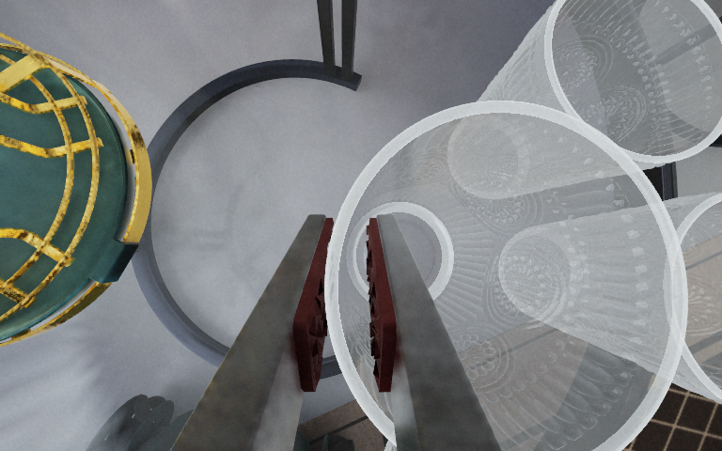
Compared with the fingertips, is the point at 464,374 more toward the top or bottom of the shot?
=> bottom
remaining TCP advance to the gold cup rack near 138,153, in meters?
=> roughly 0.098 m
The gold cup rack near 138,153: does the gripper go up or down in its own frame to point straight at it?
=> up
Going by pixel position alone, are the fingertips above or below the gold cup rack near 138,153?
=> below
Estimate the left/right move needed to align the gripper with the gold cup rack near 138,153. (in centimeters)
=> left: 14.4 cm
